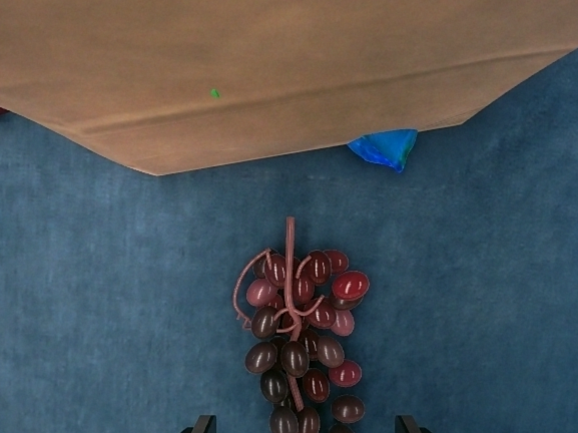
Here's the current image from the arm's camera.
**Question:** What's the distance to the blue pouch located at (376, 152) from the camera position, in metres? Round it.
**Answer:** Around 0.25 metres.

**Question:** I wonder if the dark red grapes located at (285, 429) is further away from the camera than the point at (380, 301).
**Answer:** No.

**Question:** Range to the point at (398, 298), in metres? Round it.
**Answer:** Approximately 0.27 metres.

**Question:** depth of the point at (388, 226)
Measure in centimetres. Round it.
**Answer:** About 27 centimetres from the camera.

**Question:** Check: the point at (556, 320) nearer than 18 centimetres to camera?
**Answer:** No.

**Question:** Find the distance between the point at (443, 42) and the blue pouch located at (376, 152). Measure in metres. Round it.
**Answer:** Roughly 0.12 metres in a straight line.

